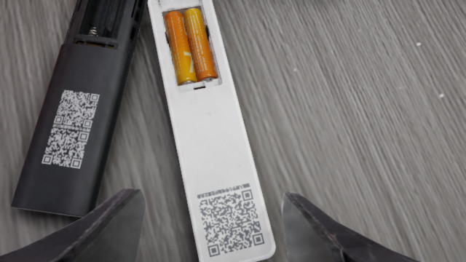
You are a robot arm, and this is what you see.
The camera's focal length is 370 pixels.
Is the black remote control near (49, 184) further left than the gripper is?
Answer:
Yes
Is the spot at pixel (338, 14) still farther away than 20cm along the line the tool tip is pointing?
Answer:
No
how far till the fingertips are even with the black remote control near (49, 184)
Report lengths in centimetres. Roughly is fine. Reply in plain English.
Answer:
Roughly 2cm ahead of the tips.
